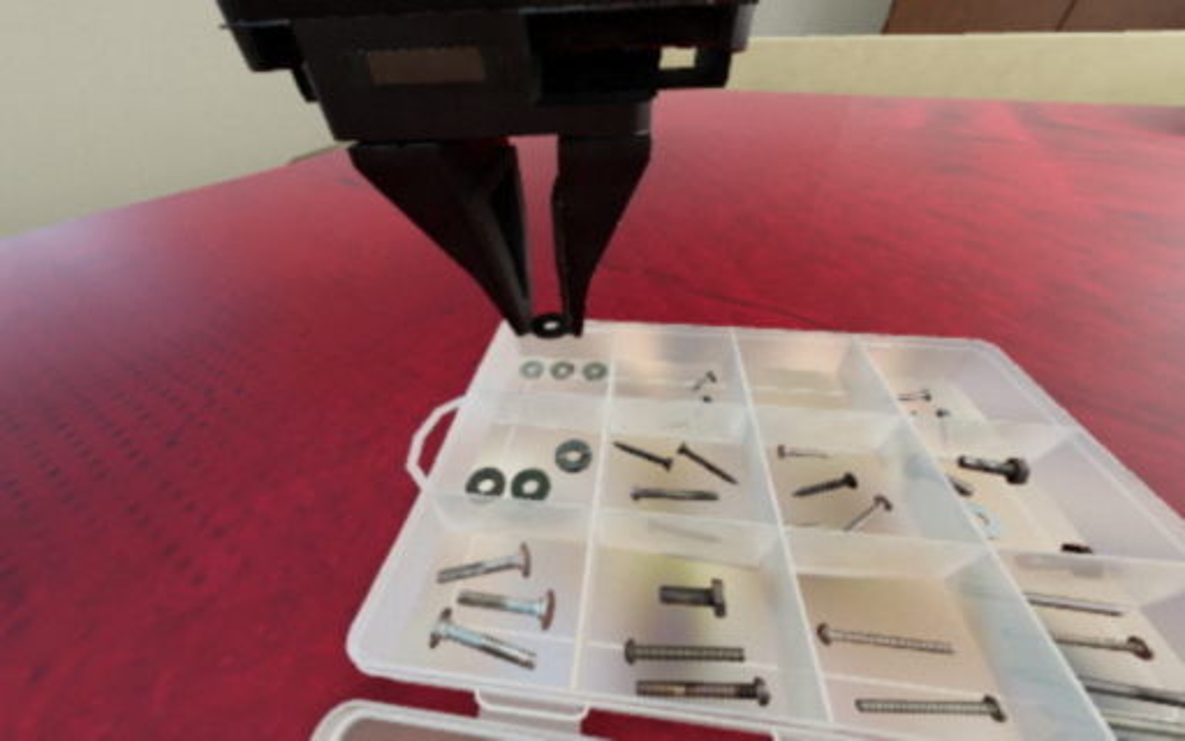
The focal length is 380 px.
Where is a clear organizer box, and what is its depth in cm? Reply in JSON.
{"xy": [906, 596], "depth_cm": 12.6}
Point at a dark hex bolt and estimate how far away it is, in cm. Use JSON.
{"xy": [720, 605], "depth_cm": 11.7}
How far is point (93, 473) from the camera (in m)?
0.174
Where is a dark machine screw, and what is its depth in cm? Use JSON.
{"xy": [720, 693], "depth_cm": 10.6}
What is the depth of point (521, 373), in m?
0.208
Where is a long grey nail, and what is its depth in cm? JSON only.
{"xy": [1114, 723], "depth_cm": 10.0}
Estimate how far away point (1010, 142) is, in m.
0.539
